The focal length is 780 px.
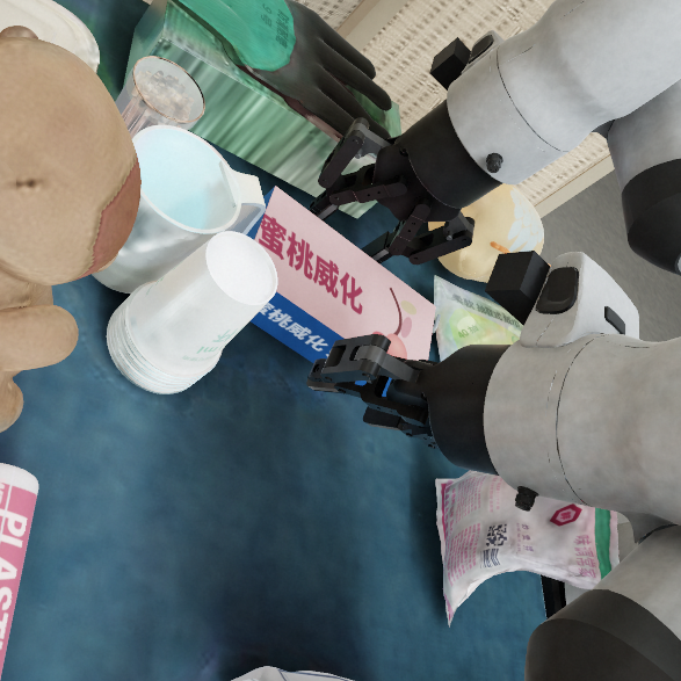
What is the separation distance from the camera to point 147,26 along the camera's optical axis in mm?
628

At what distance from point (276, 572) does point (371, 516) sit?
0.10m

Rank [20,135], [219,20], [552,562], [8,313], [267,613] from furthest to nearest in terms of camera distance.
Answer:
[219,20], [552,562], [267,613], [8,313], [20,135]

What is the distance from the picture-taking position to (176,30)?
23.29 inches

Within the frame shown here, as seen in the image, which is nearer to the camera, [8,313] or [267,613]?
[8,313]

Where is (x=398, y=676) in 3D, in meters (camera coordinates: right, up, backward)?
(0.041, -0.238, -0.554)

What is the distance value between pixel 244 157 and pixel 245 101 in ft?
0.20

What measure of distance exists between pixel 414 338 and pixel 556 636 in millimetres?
358

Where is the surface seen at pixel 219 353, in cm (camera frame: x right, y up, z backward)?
(-8.2, -0.9, -53.3)

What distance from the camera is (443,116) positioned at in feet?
1.81

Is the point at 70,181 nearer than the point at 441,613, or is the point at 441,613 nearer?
the point at 70,181

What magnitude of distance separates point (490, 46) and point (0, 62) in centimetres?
37.5

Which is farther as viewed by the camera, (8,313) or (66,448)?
(66,448)

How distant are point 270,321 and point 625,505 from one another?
0.31 m

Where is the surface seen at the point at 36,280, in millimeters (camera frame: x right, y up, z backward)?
(-130, 26, -335)

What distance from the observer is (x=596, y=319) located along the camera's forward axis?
0.41 meters

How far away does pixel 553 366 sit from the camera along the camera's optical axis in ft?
1.25

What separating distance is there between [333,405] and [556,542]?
7.79 inches

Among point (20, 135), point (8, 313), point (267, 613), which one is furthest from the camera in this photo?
point (267, 613)

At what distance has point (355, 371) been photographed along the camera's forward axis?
45.5cm

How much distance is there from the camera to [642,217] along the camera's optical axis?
50.3 cm

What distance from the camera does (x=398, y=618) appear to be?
0.58m

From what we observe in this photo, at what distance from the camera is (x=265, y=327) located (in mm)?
609
